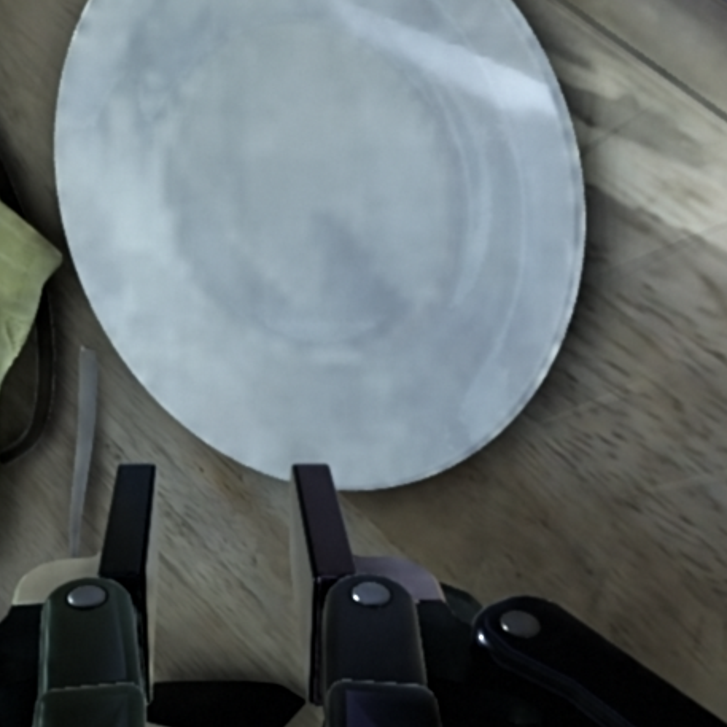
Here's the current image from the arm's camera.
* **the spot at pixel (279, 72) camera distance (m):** 0.266
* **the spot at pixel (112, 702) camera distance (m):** 0.107
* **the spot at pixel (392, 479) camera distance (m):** 0.278
